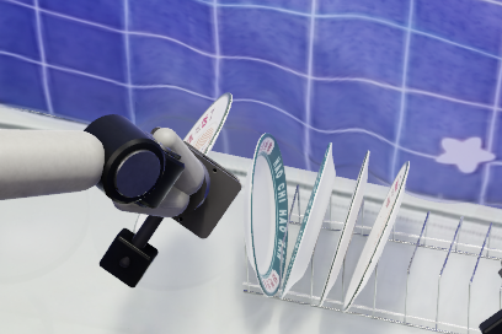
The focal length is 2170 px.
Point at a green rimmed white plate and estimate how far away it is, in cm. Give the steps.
Pixel: (274, 201)
Endpoints: (265, 132), (265, 295)
Size in pixels = 295 - 132 = 163 px
Physical size ≈ 18.0 cm
Distance = focal length · physical size / size in pixels = 2170 · 18.0 / 163 = 239.6 cm
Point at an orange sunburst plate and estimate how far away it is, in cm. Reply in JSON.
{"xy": [208, 135], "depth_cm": 224.8}
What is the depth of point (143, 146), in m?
1.890
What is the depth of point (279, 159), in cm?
246.6
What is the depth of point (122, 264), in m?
2.062
